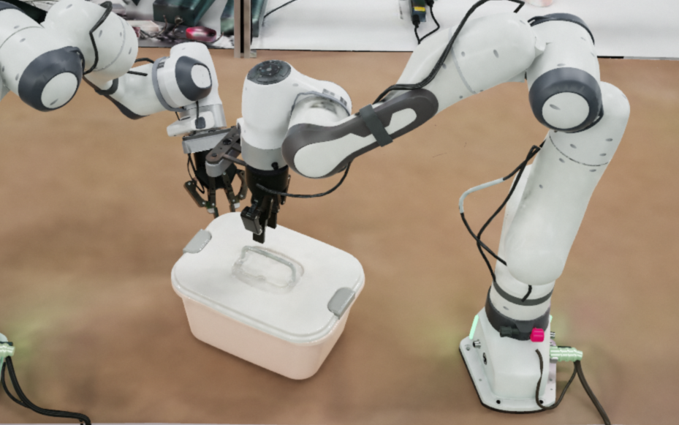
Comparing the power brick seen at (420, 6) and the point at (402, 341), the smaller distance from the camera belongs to the point at (402, 341).
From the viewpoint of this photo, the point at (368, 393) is 2.11 m away.
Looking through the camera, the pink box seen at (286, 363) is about 2.09 m away.
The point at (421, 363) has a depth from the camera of 2.17 m.
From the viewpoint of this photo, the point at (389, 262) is 2.36 m away.
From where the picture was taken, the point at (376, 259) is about 2.37 m away.
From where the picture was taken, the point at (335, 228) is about 2.43 m away.
